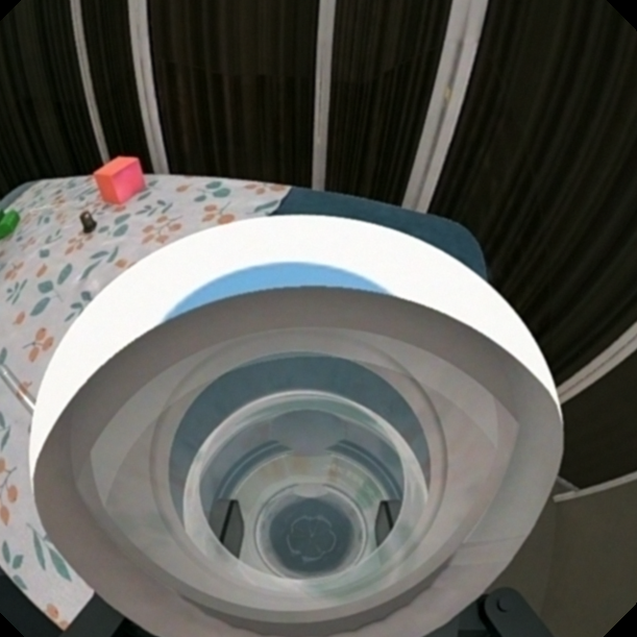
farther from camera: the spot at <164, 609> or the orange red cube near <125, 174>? The orange red cube near <125, 174>
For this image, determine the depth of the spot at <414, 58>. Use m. Approx. 0.392 meters
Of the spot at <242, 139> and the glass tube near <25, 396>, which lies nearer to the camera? The glass tube near <25, 396>
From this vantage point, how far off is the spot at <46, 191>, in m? Approx. 0.528 meters
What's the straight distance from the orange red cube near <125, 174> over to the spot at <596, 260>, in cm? Approx. 86.0 centimeters
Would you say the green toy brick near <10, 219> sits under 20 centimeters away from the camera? No
